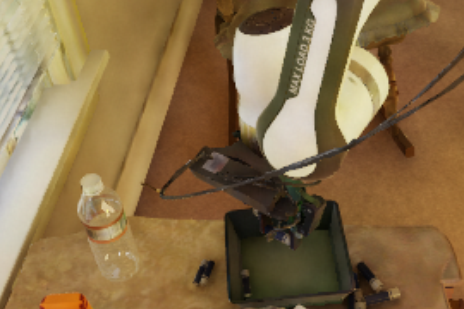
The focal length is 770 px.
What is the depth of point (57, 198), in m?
1.58
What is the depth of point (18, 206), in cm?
140.1
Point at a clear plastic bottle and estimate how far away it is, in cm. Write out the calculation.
Pixel: (122, 248)
Endpoints: (89, 241), (130, 227)
Size in pixels = sqrt((130 - 89)^2 + (241 - 227)^2) = 43 px
Physical size: about 6.2 cm
Distance from the camera = focal length * physical size / size in pixels = 770 * 6.2 / 43 = 111.0 cm
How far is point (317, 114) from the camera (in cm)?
76.1
